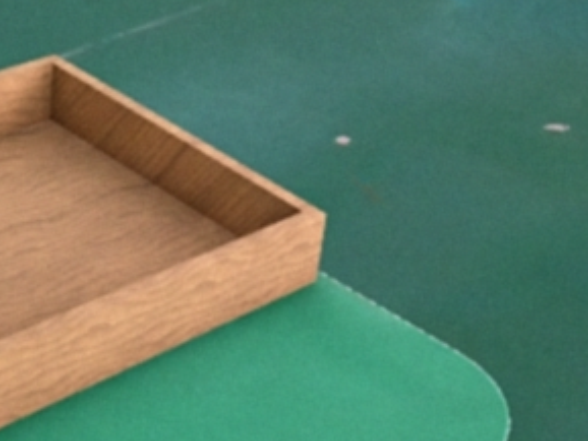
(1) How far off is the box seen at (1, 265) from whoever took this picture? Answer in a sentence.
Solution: Looking through the camera, the box seen at (1, 265) is about 2.6 ft away.
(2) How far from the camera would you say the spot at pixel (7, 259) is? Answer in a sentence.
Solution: The camera's distance to the spot at pixel (7, 259) comes out to 2.6 ft.
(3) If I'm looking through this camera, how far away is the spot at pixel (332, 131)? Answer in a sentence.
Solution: In this image, the depth of the spot at pixel (332, 131) is roughly 8.0 ft.
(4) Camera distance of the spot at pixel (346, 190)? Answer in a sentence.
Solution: In camera coordinates, the spot at pixel (346, 190) has a depth of 7.5 ft.
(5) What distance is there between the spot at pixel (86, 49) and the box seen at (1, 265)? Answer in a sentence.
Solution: A straight line from the spot at pixel (86, 49) to the box seen at (1, 265) would be 5.9 ft long.
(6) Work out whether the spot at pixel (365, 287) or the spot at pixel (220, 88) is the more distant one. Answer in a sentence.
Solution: Between the spot at pixel (365, 287) and the spot at pixel (220, 88), the object deeper in the scene is the spot at pixel (220, 88).
